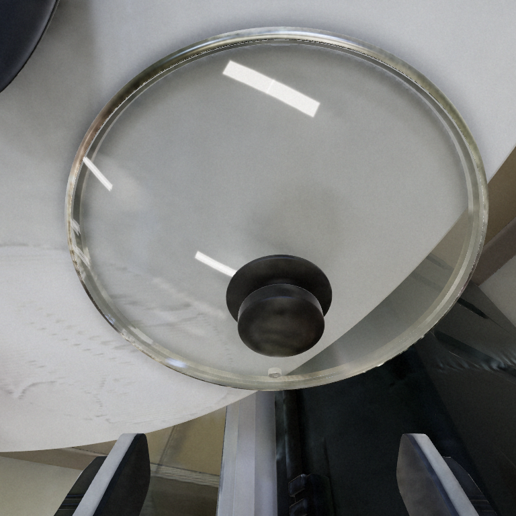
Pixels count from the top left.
Before I do anything, I need to know how wide the glass pot lid is.
Options: 36.6 in | 4.3 in | 8.8 in | 18.0 in
=> 8.8 in
